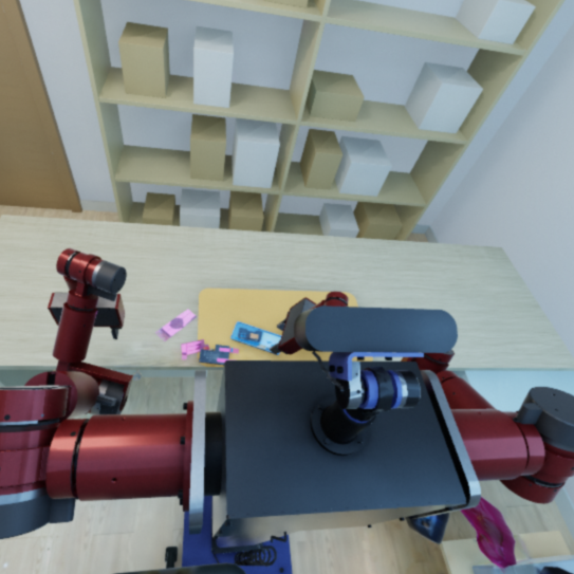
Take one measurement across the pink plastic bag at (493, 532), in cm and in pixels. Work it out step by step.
Physical size ≈ 11.1 cm
Edges: (477, 541), (507, 525)
Size in the image = √((507 − 477)² + (541 − 525)²) = 34 px
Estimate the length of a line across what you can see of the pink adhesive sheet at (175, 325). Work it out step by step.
Physical size ≈ 13.4 cm
Edges: (159, 337), (193, 313)
Size in the image = √((193 − 159)² + (337 − 313)²) = 42 px
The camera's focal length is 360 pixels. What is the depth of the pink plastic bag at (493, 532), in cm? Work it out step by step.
Depth = focal length × physical size ÷ size in the image = 360 × 11.1 ÷ 34 = 117.5 cm
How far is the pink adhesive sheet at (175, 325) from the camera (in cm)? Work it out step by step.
Depth = focal length × physical size ÷ size in the image = 360 × 13.4 ÷ 42 = 114.9 cm
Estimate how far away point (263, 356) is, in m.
1.12
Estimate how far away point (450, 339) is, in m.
0.35
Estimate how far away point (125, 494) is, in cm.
45.2
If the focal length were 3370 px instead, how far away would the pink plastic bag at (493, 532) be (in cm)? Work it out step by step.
Depth = focal length × physical size ÷ size in the image = 3370 × 11.1 ÷ 34 = 1100.2 cm
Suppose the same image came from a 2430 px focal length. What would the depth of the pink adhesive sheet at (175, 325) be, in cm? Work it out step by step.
Depth = focal length × physical size ÷ size in the image = 2430 × 13.4 ÷ 42 = 775.3 cm
